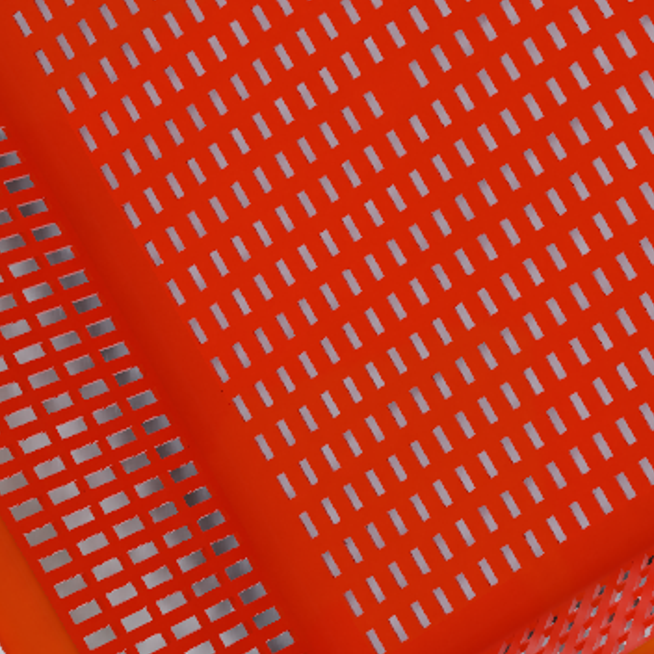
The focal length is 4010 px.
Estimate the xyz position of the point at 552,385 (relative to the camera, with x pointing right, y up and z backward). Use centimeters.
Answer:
(5.6, -1.5, -100.4)

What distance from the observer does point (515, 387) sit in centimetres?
100.7

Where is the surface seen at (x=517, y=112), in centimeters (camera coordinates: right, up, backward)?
(4.7, 5.3, -100.0)

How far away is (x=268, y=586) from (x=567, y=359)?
97 mm

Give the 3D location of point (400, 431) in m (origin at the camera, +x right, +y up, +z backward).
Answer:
(0.019, -0.027, -1.017)

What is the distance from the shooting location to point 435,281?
3.314 ft

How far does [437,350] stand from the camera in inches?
39.83

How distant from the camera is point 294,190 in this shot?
3.342 ft

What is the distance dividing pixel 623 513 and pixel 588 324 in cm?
4.8

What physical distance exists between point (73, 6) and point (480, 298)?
0.130 metres

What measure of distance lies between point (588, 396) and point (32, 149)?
0.518ft

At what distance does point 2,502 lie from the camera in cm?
94.8

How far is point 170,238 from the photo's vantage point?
1.030 meters

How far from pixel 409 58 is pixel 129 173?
81mm

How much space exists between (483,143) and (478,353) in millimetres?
53

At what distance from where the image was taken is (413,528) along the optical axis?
1018 millimetres

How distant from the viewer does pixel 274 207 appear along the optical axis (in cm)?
102.1

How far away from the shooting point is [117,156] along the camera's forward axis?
1032 millimetres
